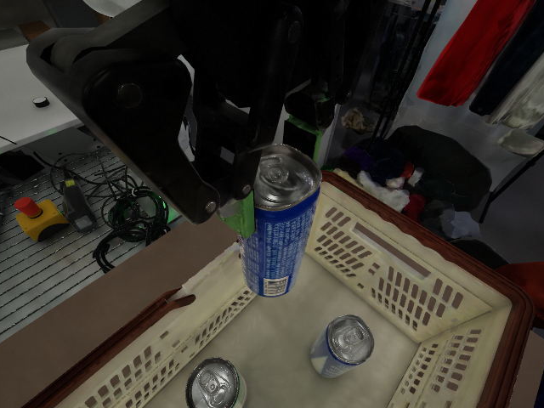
In the real scene, the point at (x=123, y=339) and the cream shopping basket at (x=507, y=313) are separated by 350 millimetres, point to point.
Comparing the emergency stop button at (x=40, y=217) and the cream shopping basket at (x=507, y=313), the more distant object is the emergency stop button.
The camera sees the point at (x=123, y=339) at a depth of 215 millimetres.
The distance between the camera and the point at (x=62, y=262) comes out to 621 millimetres.
The camera sees the point at (x=318, y=149) at a depth of 153 millimetres.
Seen from the camera, the point at (x=243, y=39) lies at a depth of 70 millimetres.
The distance from the camera to the point at (x=10, y=381) exceeds that to the point at (x=156, y=158) by 302 millimetres.
Judging by eye, the point at (x=348, y=387) is 362 millimetres from the camera.
